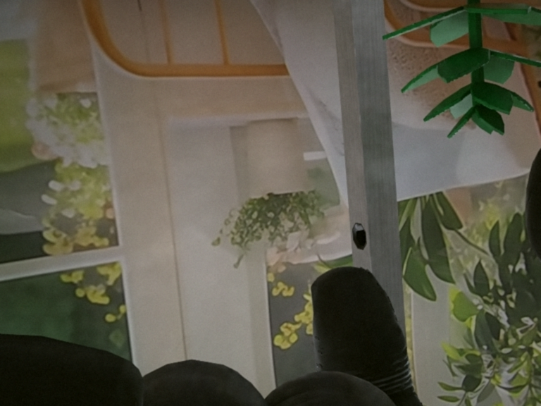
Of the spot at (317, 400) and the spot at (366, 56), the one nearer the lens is the spot at (317, 400).
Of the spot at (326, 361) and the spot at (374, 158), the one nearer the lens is the spot at (326, 361).
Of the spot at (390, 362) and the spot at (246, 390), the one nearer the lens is the spot at (246, 390).
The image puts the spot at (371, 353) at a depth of twelve centimetres.
